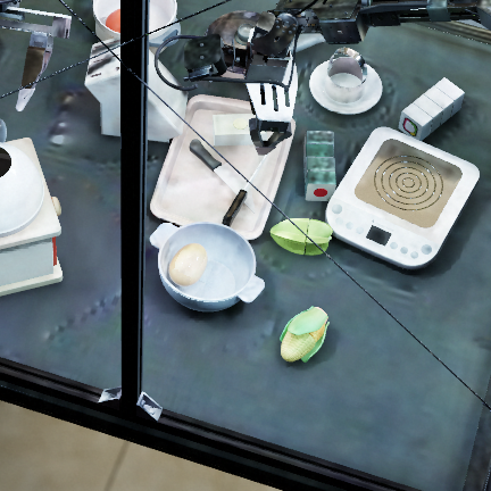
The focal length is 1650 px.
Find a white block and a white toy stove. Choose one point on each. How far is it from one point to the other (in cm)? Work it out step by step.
White block: at (425, 102), depth ≈ 220.3 cm
White toy stove: at (416, 211), depth ≈ 210.2 cm
Gap across the image ≈ 15.0 cm
Depth gap = 220.3 − 210.2 = 10.1 cm
Straight-line distance = √(gap across the image² + depth gap²) = √(15.0² + 10.1²) = 18.1 cm
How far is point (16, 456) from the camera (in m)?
2.75
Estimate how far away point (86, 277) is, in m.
2.06
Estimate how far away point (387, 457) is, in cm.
193.4
